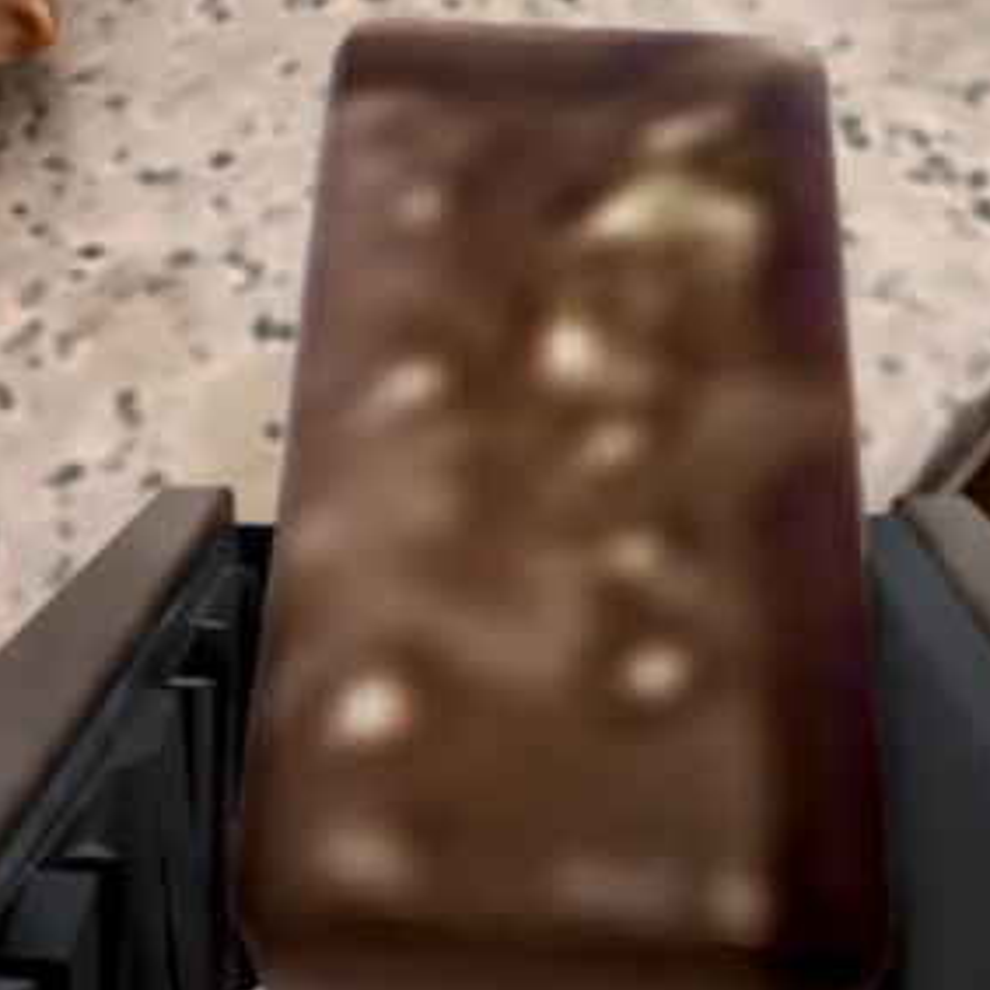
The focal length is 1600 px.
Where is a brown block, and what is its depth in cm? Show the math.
Position in the image: (561, 379)
Endpoints: (270, 564), (866, 592)
Apparent size = √((866 − 270)² + (592 − 564)²) = 597 px
Actual size ≈ 2.8 cm
Depth = focal length × actual size / apparent size = 1600 × 2.8 / 597 = 7.5 cm
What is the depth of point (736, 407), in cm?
7.9
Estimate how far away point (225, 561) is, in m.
0.074
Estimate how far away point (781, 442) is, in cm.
7.8
